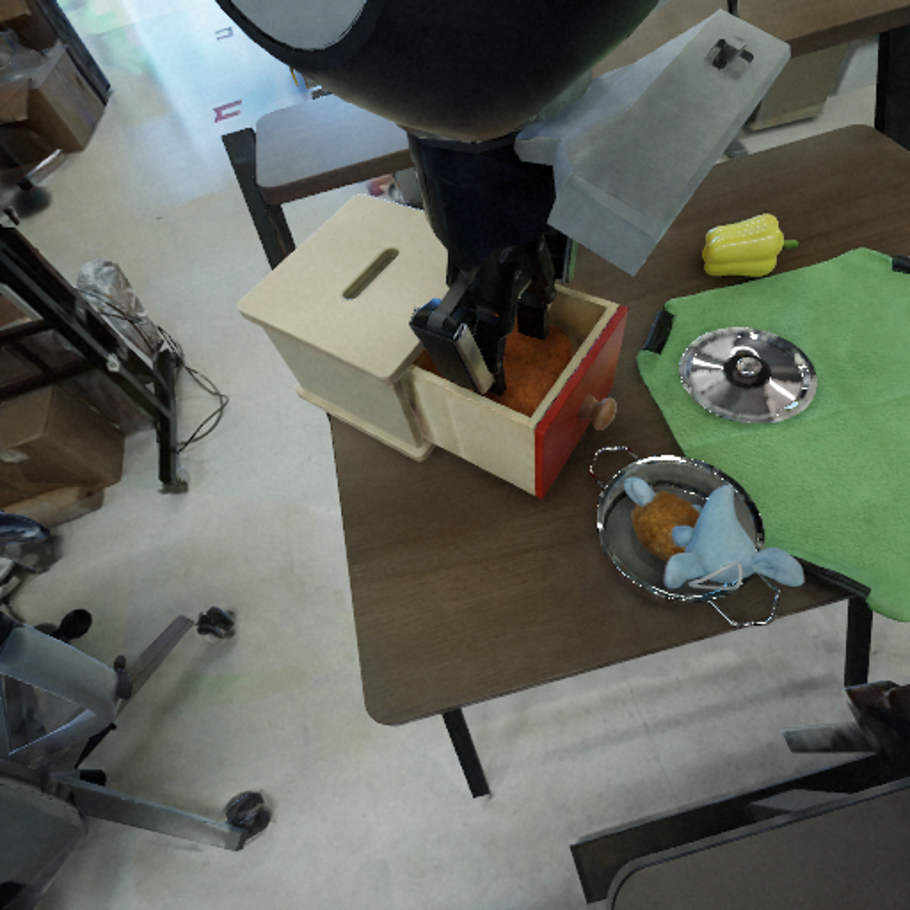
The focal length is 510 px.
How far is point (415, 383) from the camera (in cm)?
34.1
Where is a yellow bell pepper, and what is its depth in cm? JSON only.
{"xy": [731, 253], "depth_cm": 43.9}
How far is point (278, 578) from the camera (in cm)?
113.5
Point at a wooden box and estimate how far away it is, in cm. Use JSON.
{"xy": [358, 351], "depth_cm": 33.2}
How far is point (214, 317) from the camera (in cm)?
165.8
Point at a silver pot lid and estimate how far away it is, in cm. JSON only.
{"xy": [740, 358], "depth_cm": 40.6}
